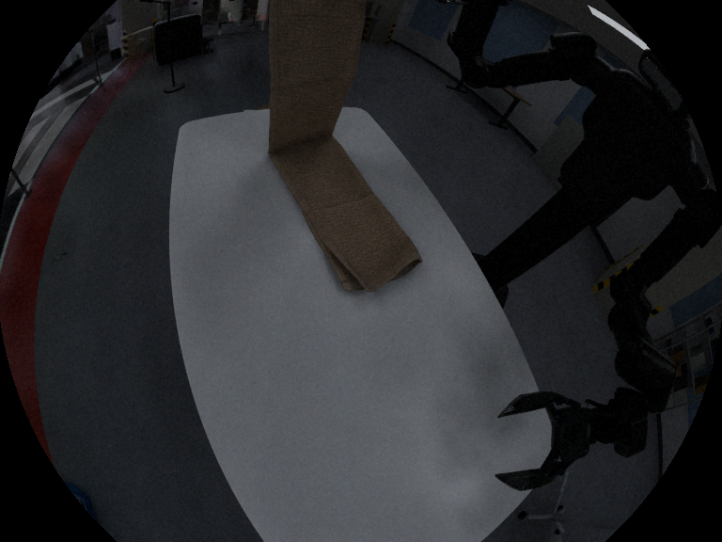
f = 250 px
> Work out how far point (206, 318) is from the camera's viewpoint. Tell me briefly.
Along the camera's viewing axis, point (206, 318) is 33 centimeters out.
> Tell me: point (413, 205) or the long brown towel at (331, 48), which is nearer the camera? Use a full sentence.
Between point (413, 205) and the long brown towel at (331, 48), the one more in the foreground is the long brown towel at (331, 48).
> What's farther from the viewpoint: point (603, 202) or point (495, 79)? Use a full sentence.
Between point (603, 202) and point (495, 79), the object deeper in the scene is point (495, 79).
